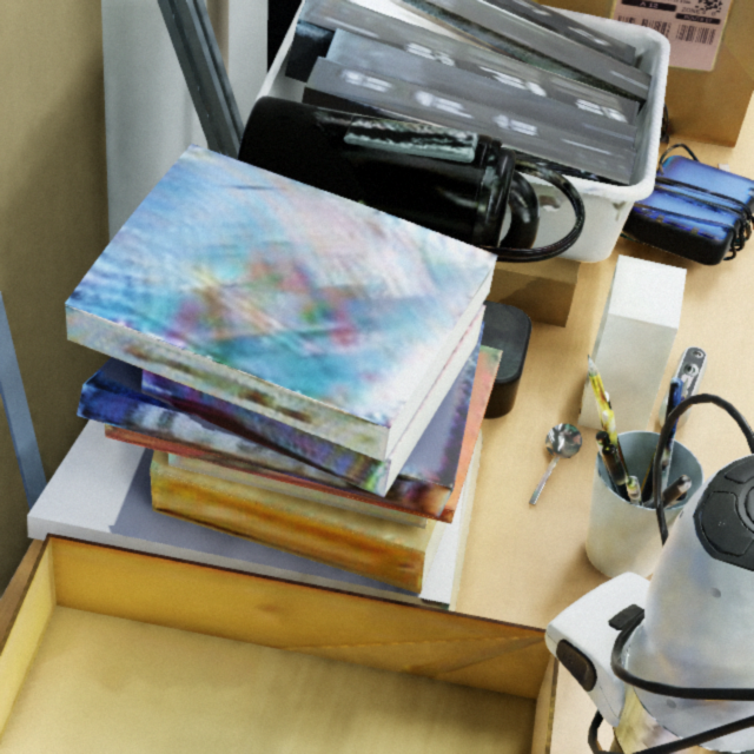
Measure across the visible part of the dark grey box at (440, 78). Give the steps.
Physical size ≈ 26.7 cm
Edge pixels: (331, 43), (634, 142)
Size in the image = sqrt((634 - 331)^2 + (142 - 43)^2) = 319 px
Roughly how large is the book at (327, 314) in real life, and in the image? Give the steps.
Physical size ≈ 22.7 cm
Edge pixels: (117, 233), (446, 360)
Size in the image = sqrt((446 - 117)^2 + (360 - 233)^2) = 353 px
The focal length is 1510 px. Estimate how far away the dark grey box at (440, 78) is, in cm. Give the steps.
Depth = focal length * physical size / size in the image = 1510 * 26.7 / 319 = 126.4 cm
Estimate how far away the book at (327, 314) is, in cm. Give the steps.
Depth = focal length * physical size / size in the image = 1510 * 22.7 / 353 = 97.1 cm
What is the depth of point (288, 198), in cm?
101.4
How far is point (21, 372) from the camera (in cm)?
177.7
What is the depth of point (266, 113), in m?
1.10
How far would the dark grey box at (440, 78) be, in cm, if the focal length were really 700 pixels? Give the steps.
Depth = focal length * physical size / size in the image = 700 * 26.7 / 319 = 58.6 cm
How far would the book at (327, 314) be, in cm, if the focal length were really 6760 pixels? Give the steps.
Depth = focal length * physical size / size in the image = 6760 * 22.7 / 353 = 434.7 cm
